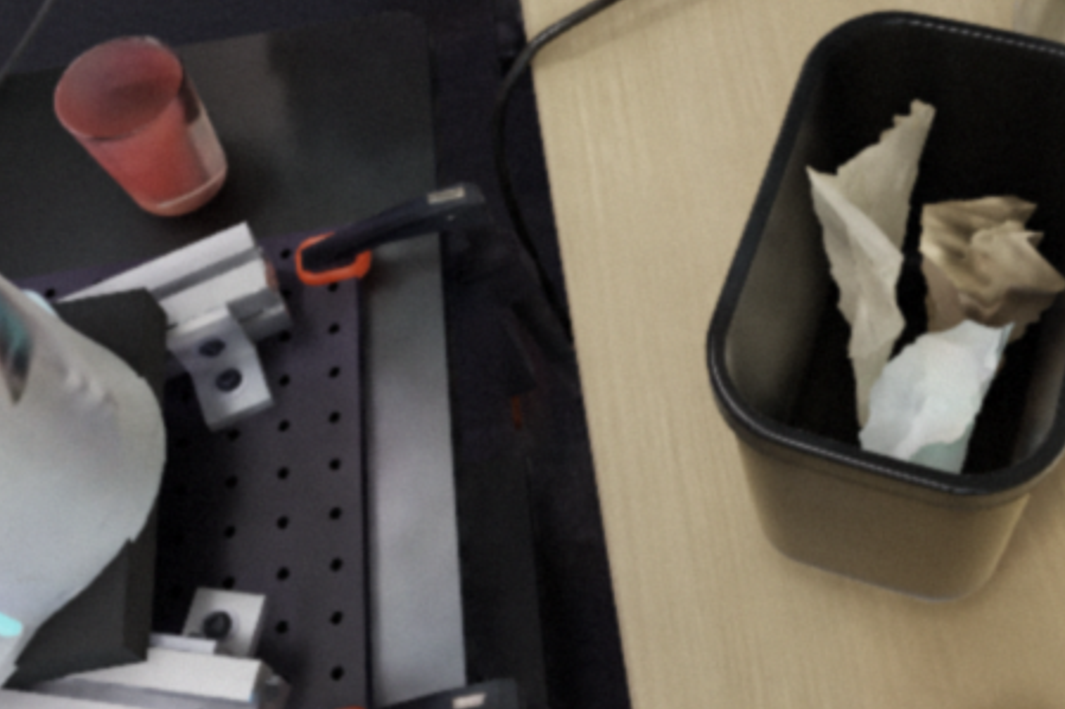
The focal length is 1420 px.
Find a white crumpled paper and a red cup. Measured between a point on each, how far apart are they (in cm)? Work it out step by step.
White crumpled paper: pixel (952, 390), depth ~ 51.6 cm
Red cup: pixel (126, 105), depth ~ 78.7 cm
Offset across the image ~ 42.5 cm
Depth offset = 78.7 - 51.6 = 27.1 cm
Total distance = sqrt(offset across the image**2 + depth offset**2) = sqrt(42.5**2 + 27.1**2) = 50.4 cm
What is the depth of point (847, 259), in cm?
55.9
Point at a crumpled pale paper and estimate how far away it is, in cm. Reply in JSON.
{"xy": [888, 167], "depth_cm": 56.0}
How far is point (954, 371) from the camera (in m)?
0.518
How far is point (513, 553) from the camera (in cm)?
140.4
